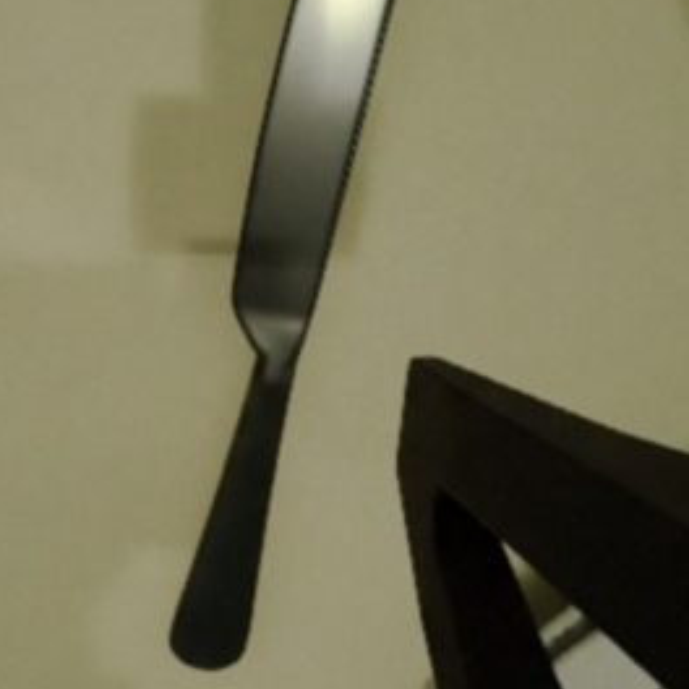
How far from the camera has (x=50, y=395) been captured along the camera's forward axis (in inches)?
9.98

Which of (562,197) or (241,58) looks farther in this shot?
(562,197)

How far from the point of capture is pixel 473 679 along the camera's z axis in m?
0.098

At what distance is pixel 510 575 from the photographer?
104 mm

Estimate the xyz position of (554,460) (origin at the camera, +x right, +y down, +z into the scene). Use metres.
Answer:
(0.014, 0.008, 0.078)

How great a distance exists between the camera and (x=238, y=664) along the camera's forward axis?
31.7 centimetres

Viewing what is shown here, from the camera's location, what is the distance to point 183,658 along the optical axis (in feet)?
1.003

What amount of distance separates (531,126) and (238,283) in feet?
0.223

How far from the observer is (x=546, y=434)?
0.082 meters

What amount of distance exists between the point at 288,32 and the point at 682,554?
0.166m

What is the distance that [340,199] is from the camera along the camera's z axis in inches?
9.08

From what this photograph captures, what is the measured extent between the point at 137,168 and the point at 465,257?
74mm

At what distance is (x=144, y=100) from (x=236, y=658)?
163 mm

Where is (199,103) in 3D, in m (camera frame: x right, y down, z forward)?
(-0.029, -0.048, 0.217)

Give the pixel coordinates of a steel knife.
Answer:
[275,280]

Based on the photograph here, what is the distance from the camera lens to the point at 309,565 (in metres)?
0.297

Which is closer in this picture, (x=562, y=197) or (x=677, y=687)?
(x=677, y=687)

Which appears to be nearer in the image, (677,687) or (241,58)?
(677,687)
